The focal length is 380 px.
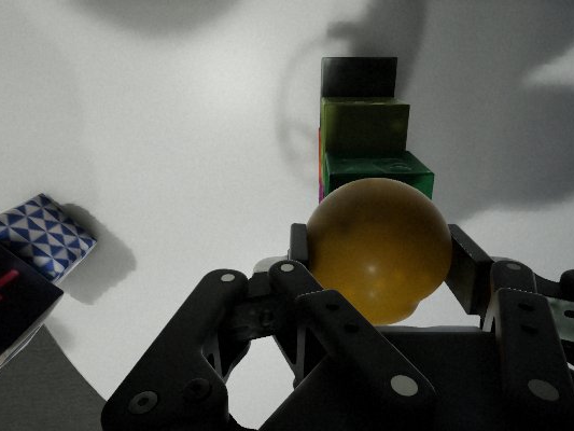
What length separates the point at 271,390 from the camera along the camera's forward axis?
471 millimetres

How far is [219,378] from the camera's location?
0.078 metres

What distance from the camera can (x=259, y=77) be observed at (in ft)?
1.092

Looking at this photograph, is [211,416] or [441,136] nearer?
[211,416]

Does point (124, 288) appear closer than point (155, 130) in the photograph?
No

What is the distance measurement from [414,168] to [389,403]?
0.165m

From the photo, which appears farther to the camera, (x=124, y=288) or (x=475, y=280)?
(x=124, y=288)

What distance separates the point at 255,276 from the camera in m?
0.128

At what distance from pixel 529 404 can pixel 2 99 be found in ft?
1.460

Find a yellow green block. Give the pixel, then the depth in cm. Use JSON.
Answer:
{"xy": [363, 116], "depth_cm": 24.0}

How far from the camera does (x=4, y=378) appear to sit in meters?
1.507

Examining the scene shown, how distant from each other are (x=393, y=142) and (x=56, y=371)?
66.96 inches

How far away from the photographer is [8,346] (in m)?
0.269

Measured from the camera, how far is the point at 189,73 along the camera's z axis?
1.099ft

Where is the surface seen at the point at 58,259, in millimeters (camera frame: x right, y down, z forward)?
(-212, 40, 348)

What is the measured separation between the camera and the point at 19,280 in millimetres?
305

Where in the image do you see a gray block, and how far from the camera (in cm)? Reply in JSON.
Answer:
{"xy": [369, 69], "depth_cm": 27.9}

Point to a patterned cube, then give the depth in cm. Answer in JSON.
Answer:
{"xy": [44, 239], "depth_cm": 35.0}

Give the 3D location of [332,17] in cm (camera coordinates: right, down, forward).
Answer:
(3.8, -16.5, 31.3)

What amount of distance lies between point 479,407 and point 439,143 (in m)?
0.310
